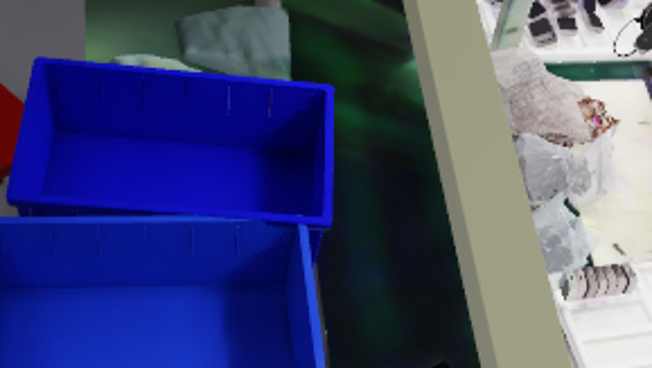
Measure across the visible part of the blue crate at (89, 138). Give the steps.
Real span: about 52.0 cm
Opposite edges: (20, 123), (331, 178)
Apparent span = sqrt((331 - 20)^2 + (178 - 123)^2) = 316 px
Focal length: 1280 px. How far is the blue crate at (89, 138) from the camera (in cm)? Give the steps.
Depth = focal length * real span / apparent span = 1280 * 52.0 / 316 = 210.6 cm
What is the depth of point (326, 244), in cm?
228.5
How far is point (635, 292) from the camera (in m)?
2.337
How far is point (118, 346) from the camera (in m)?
2.083
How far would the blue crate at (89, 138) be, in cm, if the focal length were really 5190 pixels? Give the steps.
Depth = focal length * real span / apparent span = 5190 * 52.0 / 316 = 854.1 cm
